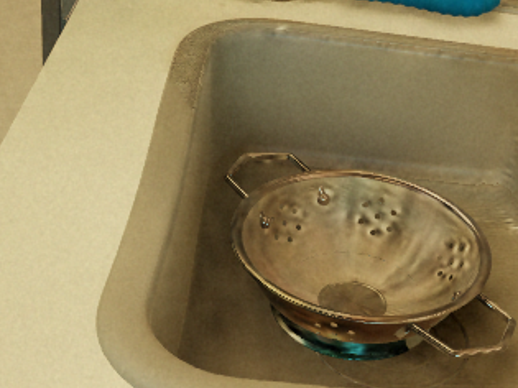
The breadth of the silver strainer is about 0.095 meters.
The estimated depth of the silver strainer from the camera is 0.422 meters.
